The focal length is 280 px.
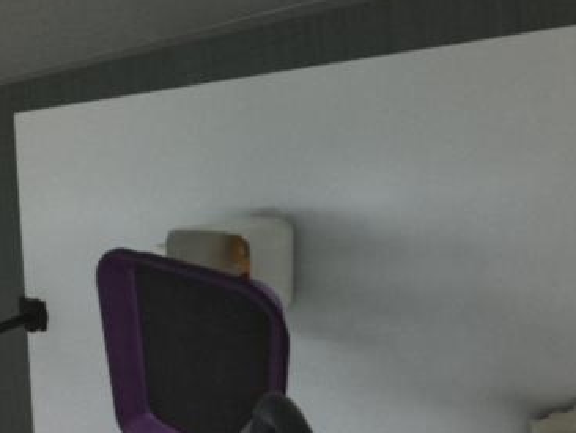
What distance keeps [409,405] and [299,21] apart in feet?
3.482

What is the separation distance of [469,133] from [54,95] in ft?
5.828

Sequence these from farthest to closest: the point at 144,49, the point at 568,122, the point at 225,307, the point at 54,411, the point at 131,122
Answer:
the point at 144,49
the point at 54,411
the point at 131,122
the point at 568,122
the point at 225,307

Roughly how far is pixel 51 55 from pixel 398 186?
5.170 ft

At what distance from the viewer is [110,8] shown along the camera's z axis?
81.4 centimetres

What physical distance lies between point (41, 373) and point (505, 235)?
1.961 ft

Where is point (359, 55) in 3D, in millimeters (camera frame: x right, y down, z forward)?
(210, -503, 902)

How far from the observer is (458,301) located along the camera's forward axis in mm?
234

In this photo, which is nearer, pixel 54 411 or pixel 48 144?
pixel 48 144

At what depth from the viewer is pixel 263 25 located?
37.97 inches

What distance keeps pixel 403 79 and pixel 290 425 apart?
0.249 metres

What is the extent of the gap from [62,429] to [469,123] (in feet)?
2.053

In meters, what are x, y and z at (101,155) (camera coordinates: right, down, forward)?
(-0.232, -0.076, 0.312)

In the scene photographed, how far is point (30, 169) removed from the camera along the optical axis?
1.143 feet

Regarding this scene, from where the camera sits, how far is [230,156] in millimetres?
269

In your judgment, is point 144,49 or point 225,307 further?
point 144,49

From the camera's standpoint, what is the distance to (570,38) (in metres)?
0.203

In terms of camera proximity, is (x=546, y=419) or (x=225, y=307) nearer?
(x=225, y=307)

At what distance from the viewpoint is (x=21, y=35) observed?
3.003 feet

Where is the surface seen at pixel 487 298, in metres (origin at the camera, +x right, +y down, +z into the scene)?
(0.141, 0.059, 0.229)

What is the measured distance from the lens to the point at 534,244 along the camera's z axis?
0.219 m

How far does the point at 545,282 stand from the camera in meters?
0.220

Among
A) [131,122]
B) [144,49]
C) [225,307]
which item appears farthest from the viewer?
[144,49]
